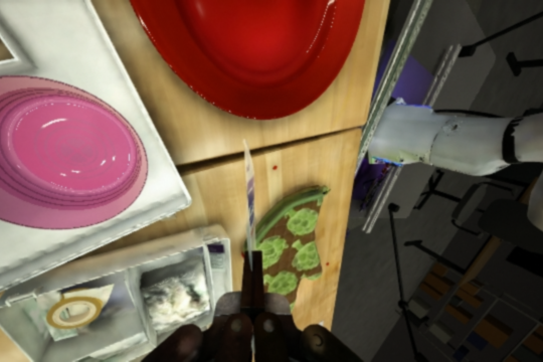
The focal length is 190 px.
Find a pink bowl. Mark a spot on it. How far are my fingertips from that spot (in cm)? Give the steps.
Where the fingertips would meet: at (254, 262), depth ≈ 12.3 cm
Pink bowl: at (3, 127), depth ≈ 15.6 cm
Forward = object depth - fingertip depth = 15.6 - 12.3 = 3.3 cm
Right of the fingertips ≈ -20.4 cm
Down from the fingertips ≈ -9.6 cm
Distance = √(forward² + right² + down²) = √(3.3² + (-20.4)² + (-9.6)²) = 22.8 cm
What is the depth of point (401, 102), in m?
0.518
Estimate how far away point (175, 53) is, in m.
0.174
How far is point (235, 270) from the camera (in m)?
0.350
